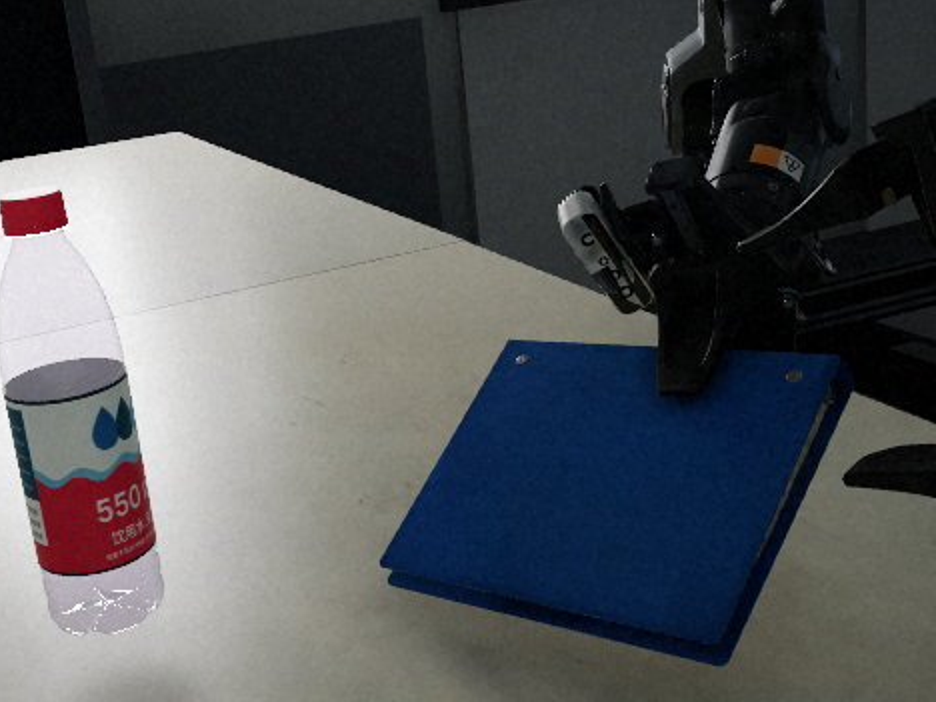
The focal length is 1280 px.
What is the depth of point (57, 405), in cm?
61.9
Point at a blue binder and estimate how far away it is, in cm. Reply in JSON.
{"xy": [621, 521], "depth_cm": 57.5}
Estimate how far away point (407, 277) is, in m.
1.256
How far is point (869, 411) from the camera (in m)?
0.806
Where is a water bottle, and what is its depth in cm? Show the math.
Pixel: (35, 339)
Endpoints: (36, 234), (113, 633)
Size in pixels = √((113 - 36)² + (633 - 234)²) = 406 px
Real size ≈ 20.7 cm
Distance from the camera = focal length × real size / size in pixels = 1280 × 20.7 / 406 = 65.3 cm
